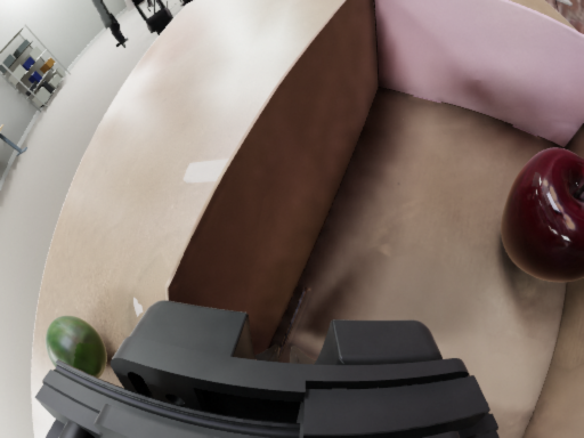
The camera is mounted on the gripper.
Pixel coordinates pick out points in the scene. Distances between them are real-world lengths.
The vector from the point at x=142, y=270 to the point at x=105, y=177 has a length of 16.5 centimetres.
The point at x=405, y=204 and the point at x=542, y=257 sit about 10.4 centimetres from each other.
The camera is separated from the point at x=142, y=270 by 22.0 centimetres.
The straight-line distance between the point at x=544, y=142 and the point at x=528, y=244 is 15.9 centimetres.
The scene depth at the point at x=528, y=244 is 10.1 centimetres.
Comparing the point at x=542, y=257 with the point at x=544, y=142, the object at greater depth is the point at x=544, y=142.
